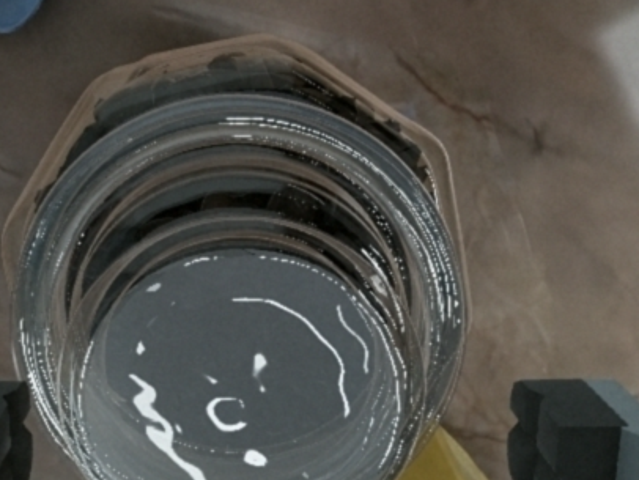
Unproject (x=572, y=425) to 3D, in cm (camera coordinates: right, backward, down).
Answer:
(3.3, -10.9, 2.5)

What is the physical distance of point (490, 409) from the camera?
13.11 inches

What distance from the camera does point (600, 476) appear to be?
0.365 feet

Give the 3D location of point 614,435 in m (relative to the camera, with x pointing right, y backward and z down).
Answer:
(0.039, -0.110, 0.026)

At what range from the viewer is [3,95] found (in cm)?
27.4

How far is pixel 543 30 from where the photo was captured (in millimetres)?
291

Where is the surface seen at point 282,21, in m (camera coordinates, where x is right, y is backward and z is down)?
(-0.014, -0.278, -0.082)

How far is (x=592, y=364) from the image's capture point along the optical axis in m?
0.332

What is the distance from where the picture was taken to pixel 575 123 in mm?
302

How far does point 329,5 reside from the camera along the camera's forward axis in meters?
0.279

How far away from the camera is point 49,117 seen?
27.8 centimetres

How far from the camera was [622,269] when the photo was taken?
12.66 inches
